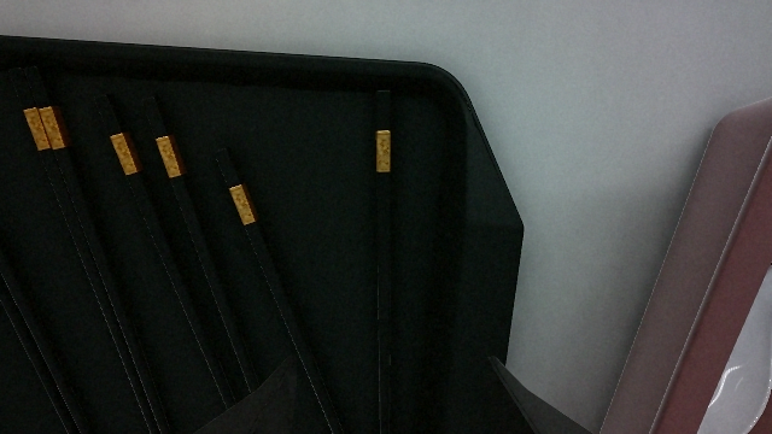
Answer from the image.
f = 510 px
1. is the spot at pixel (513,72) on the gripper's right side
Yes
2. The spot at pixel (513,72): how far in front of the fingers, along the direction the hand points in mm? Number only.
62
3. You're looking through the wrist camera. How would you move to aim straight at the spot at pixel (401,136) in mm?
right: 5, then up: 89
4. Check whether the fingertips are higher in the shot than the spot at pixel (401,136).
No
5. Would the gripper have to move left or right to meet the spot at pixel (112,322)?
left
